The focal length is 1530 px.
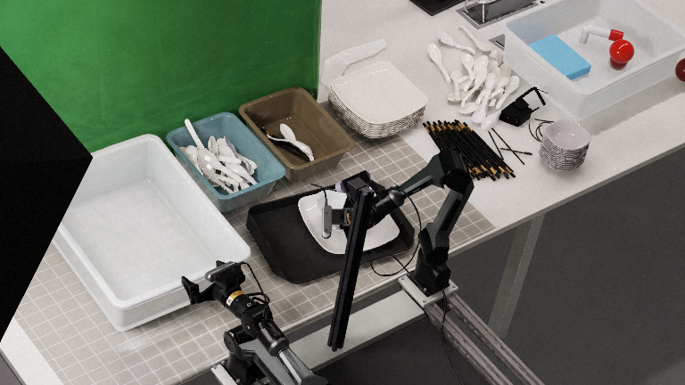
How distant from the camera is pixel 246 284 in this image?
4.02 metres

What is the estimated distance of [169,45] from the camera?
4.07 meters

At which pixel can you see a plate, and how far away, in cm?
(380, 90), 455.5 cm

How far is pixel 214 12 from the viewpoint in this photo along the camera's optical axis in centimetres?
409.4

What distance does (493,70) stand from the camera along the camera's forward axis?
4738 mm

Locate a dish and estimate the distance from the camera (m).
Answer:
(571, 129), 4.496 m

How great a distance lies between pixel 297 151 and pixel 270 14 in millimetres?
420

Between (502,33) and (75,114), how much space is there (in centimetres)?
156.5

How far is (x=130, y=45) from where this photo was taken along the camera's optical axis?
13.051 feet

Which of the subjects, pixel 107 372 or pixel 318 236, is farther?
pixel 318 236

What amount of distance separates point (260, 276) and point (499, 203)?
0.77 metres

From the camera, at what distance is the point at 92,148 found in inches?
163.11

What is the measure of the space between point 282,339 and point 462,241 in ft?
2.69

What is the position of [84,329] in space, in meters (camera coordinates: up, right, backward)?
(-0.344, -0.649, -3.843)

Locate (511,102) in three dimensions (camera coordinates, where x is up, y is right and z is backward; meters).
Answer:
(0.278, 0.518, -4.689)

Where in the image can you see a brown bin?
(322, 128)

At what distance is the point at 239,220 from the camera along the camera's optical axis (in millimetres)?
4187

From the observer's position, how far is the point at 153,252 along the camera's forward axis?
13.278 ft

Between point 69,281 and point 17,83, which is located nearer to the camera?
point 17,83

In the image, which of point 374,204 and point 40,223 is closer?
point 40,223
